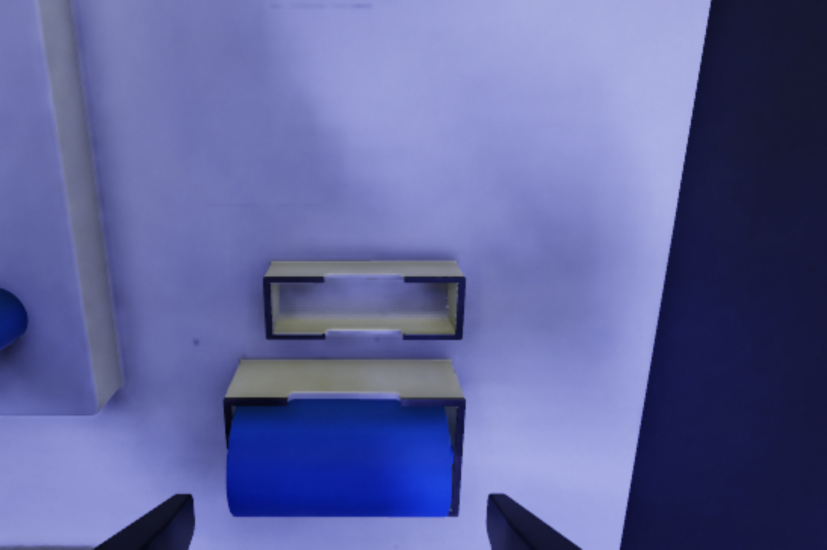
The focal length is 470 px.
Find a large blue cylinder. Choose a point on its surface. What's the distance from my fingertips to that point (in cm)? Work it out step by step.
Where the fingertips would meet: pixel (340, 505), depth ≈ 11.7 cm
Large blue cylinder: pixel (363, 449), depth ≈ 12.2 cm
Ahead = object depth − fingertip depth = 12.2 − 11.7 = 0.5 cm
Right of the fingertips ≈ 0.6 cm
Down from the fingertips ≈ -1.1 cm
Distance = √(ahead² + right² + down²) = √(0.5² + 0.6² + (-1.1)²) = 1.3 cm
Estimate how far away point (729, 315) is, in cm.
15.0
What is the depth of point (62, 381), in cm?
13.4
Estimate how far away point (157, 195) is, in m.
0.136
